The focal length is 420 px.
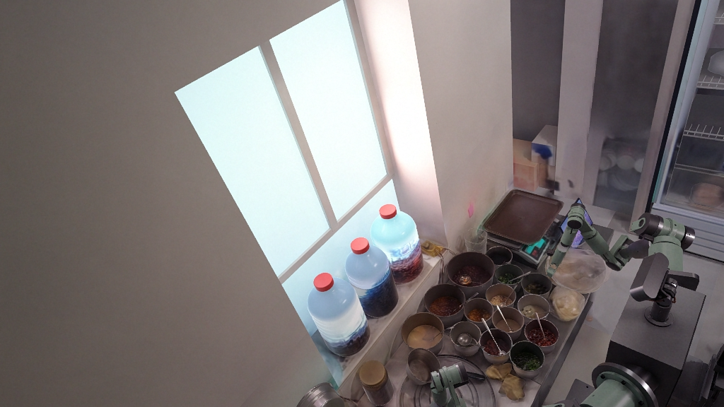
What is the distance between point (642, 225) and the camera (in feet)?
4.786

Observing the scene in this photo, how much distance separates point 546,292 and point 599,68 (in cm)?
169.1

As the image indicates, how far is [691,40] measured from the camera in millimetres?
2152

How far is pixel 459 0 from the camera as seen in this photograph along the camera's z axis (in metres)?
1.601

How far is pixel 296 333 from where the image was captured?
1.397 m

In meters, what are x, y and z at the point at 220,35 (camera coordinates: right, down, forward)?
(-0.316, -0.374, 0.932)

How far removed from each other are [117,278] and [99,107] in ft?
1.193

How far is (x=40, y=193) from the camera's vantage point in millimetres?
758

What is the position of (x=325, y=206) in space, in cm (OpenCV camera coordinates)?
(-14.8, 1.3, 170.2)

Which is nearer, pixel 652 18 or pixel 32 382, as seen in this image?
pixel 32 382

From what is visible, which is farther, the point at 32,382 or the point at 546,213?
the point at 546,213

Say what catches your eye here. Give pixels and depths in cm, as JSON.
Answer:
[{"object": "brown tray", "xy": [520, 221], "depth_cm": 227.5}]

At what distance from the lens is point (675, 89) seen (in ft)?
7.642

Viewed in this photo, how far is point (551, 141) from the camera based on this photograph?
134.27 inches

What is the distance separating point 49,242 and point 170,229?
23.1 cm

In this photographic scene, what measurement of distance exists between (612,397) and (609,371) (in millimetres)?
79

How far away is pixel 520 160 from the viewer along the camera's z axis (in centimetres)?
363.9

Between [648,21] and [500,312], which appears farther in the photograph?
[648,21]
